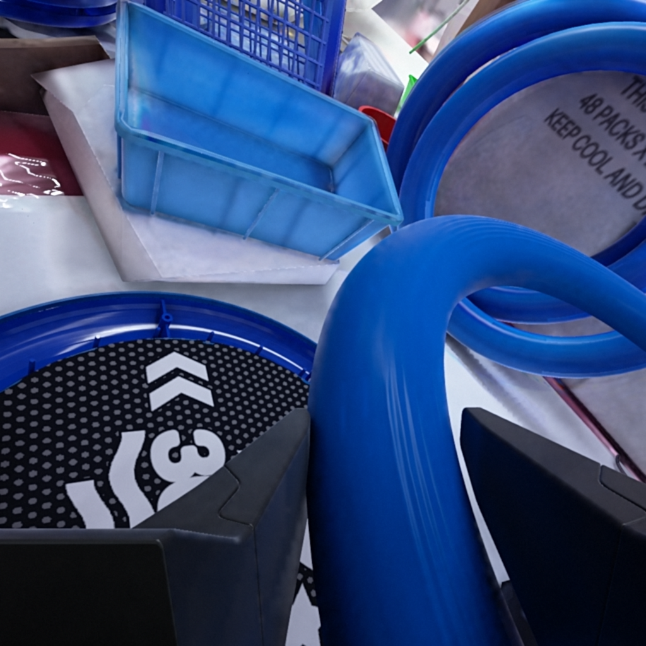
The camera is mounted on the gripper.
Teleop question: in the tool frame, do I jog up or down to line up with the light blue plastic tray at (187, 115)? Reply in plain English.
To aim directly at the light blue plastic tray at (187, 115), the end effector must shift, in its own frame, up.
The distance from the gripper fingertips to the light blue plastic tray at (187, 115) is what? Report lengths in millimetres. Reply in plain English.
About 325 millimeters.
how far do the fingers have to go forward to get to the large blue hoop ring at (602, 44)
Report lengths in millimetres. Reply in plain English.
I'd say 324 millimeters.
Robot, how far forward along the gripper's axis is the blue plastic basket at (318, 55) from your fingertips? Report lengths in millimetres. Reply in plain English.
340 millimeters.
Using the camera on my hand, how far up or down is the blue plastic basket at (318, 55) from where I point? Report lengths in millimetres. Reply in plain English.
Approximately 168 millimeters up.
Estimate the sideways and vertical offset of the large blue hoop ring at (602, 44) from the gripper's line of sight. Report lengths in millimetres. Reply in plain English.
It needs 211 millimeters to the right and 171 millimeters up.
